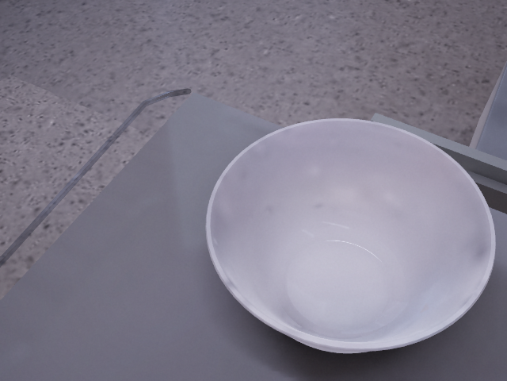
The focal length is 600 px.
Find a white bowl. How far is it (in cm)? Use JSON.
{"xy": [297, 214], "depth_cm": 32.1}
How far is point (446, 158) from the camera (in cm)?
28.5
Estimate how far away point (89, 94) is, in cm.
175.3
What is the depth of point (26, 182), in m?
1.54
